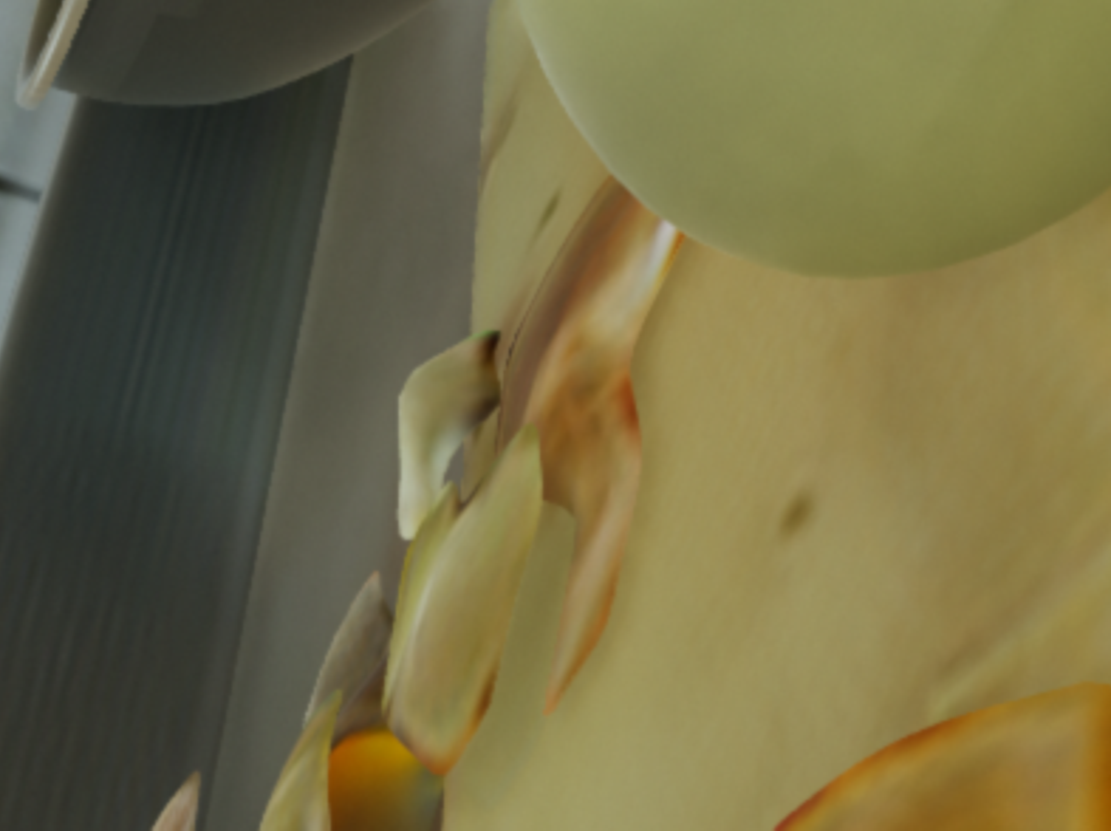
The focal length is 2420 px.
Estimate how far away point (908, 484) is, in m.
0.193
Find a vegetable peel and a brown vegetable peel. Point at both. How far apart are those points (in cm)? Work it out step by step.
Vegetable peel: pixel (467, 561), depth ≈ 27.4 cm
Brown vegetable peel: pixel (595, 337), depth ≈ 27.2 cm
Offset across the image ≈ 2.9 cm
Depth offset = 27.4 - 27.2 = 0.2 cm
Straight-line distance = √(offset across the image² + depth offset²) = √(2.9² + 0.2²) = 2.9 cm
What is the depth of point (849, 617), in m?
0.195
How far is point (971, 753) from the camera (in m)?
0.161
